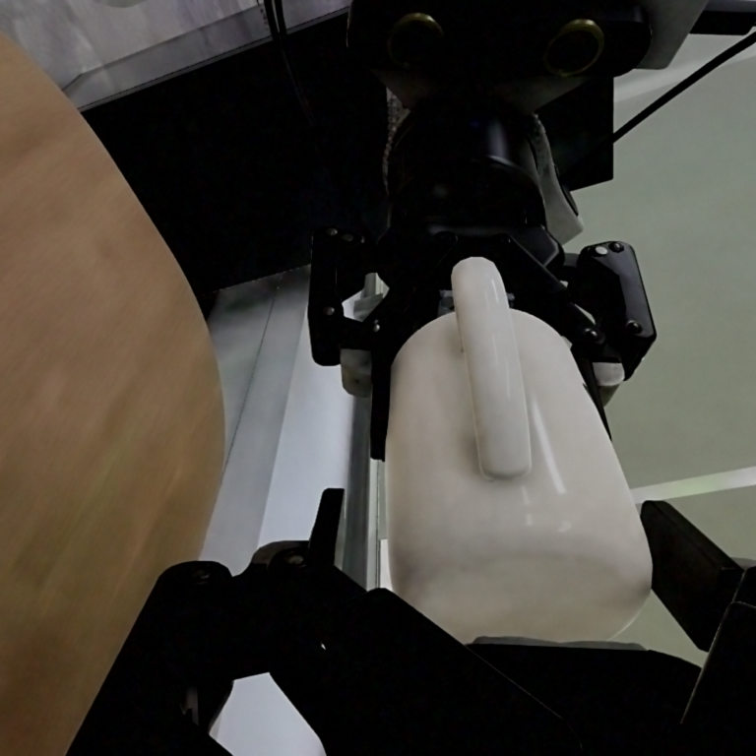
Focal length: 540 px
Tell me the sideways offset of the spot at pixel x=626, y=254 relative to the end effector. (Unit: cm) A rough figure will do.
Measured sideways from the fingers, the position of the spot at pixel x=626, y=254 is 7 cm to the right.
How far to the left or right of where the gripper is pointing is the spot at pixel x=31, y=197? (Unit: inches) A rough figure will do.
The lateral offset of the spot at pixel x=31, y=197 from the gripper fingertips is 12 in to the left.
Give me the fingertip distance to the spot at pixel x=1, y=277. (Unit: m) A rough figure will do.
Measured from the fingertips, the spot at pixel x=1, y=277 is 0.37 m away.
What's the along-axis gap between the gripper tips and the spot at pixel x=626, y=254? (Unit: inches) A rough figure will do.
Depth-wise, along the approach, the spot at pixel x=626, y=254 lies in front of the fingers by 3 in.
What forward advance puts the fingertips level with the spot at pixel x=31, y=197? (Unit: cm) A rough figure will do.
Ignoring sideways offset, the spot at pixel x=31, y=197 is ahead of the fingertips along the approach axis by 27 cm.
